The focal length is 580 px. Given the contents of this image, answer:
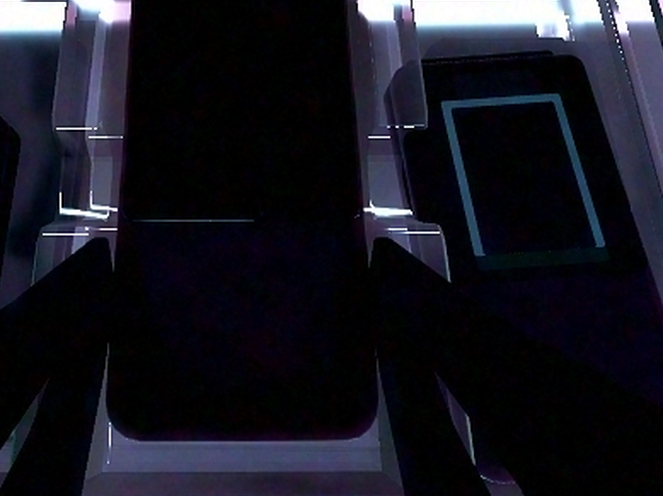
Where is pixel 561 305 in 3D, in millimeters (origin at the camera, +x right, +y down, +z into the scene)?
(52, 12, 150)

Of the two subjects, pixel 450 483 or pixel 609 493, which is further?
pixel 450 483

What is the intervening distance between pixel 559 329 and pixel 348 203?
0.061 metres

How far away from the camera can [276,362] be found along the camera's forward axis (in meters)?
0.116

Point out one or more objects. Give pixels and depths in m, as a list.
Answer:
- rounded rectangular slab (271, 365): 0.116 m

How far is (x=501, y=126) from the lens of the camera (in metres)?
0.157

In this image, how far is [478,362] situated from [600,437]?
0.052 ft

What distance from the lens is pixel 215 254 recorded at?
11.8cm

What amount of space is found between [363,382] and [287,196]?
0.039 m

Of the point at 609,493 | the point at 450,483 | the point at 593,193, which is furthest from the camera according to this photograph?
the point at 593,193

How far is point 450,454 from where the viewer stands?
0.341 ft

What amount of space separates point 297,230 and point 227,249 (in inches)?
0.59

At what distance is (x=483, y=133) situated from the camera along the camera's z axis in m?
0.156

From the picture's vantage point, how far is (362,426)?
11.7 cm

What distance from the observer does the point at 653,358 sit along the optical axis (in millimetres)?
150

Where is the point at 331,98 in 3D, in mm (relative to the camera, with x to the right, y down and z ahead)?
(-1, -34, 126)

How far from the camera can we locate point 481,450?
140mm
